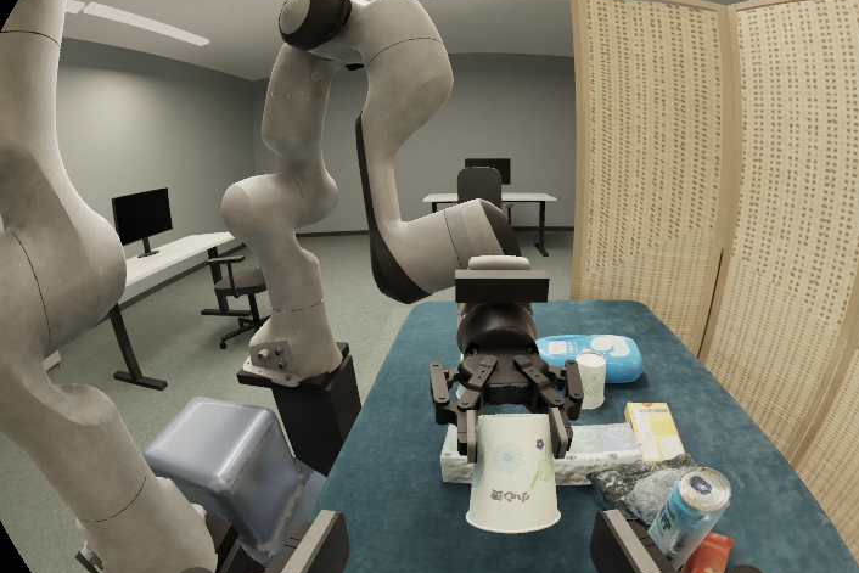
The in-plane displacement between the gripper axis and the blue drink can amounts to 184 millimetres right and 129 millimetres down.
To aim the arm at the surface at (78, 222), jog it 309 millimetres left and 133 millimetres up.
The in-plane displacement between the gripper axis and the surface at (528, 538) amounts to 71 millimetres right and 213 millimetres down.
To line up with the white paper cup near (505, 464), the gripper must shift right.
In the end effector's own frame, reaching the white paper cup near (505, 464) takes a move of 25 millimetres right, 36 millimetres down and 117 millimetres forward.
